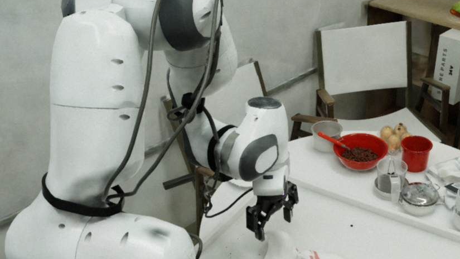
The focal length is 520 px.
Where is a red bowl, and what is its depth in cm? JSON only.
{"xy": [379, 148], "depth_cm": 161.4}
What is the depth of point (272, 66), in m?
2.318
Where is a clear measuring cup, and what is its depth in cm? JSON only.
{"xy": [386, 185], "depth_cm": 144.7}
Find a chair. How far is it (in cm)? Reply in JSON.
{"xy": [381, 63], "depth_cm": 248.6}
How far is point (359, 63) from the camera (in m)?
2.477
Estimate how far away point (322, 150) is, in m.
1.656
